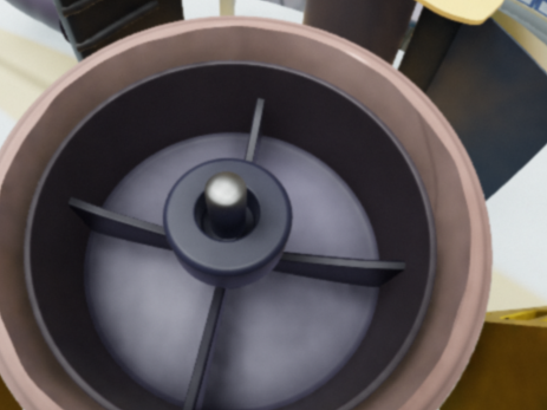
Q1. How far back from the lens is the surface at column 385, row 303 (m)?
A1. about 0.069 m

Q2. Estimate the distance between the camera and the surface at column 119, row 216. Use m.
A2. about 0.068 m

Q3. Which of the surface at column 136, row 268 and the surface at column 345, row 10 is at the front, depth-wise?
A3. the surface at column 136, row 268

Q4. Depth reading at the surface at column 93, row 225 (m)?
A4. about 0.073 m

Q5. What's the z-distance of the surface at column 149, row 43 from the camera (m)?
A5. about 0.063 m

